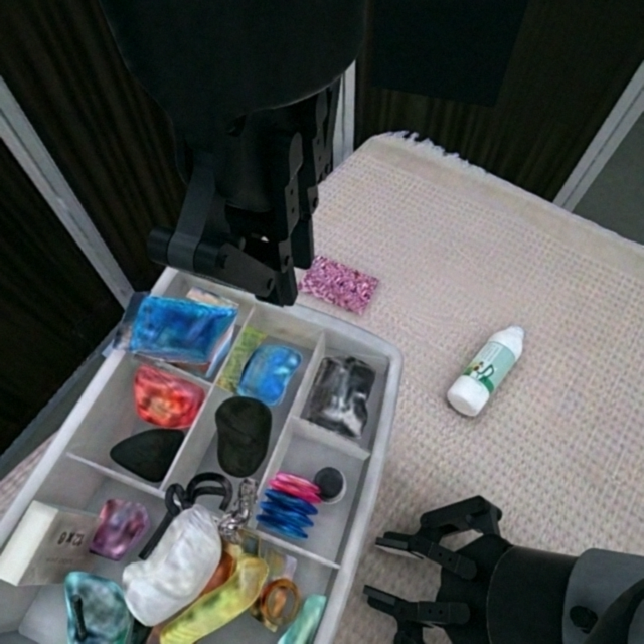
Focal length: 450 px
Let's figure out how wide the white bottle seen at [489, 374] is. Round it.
About 3cm, judging by the image.
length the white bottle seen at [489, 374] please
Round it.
My estimate is 11cm.
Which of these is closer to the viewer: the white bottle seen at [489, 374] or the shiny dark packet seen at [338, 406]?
The shiny dark packet, by the look of it.
